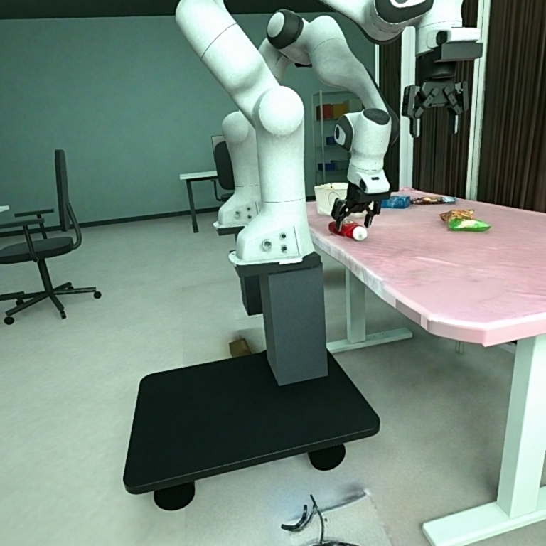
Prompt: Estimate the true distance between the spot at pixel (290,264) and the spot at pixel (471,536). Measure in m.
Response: 0.830 metres

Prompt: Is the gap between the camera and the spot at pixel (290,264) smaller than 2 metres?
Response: yes

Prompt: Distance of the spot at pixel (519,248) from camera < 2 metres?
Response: yes

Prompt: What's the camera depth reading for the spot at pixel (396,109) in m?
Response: 2.335 metres

